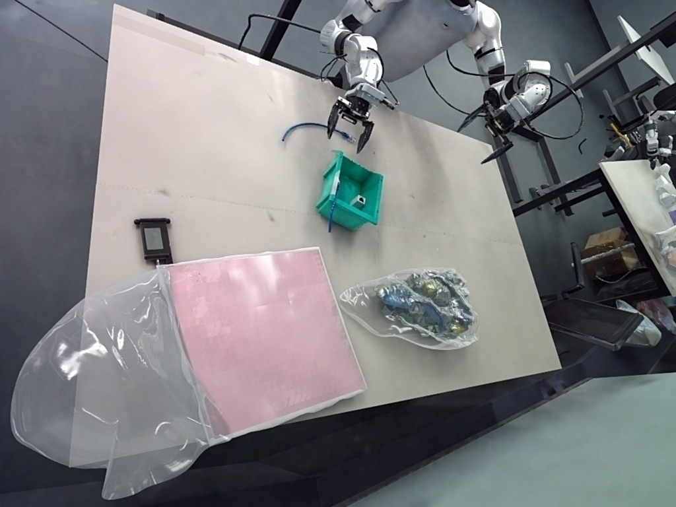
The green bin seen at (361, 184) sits 0.901 meters from the camera.
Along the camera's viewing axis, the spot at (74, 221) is 1.232 meters out.
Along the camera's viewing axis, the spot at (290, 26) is 2.197 meters out.
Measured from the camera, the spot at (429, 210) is 1.020 meters away.
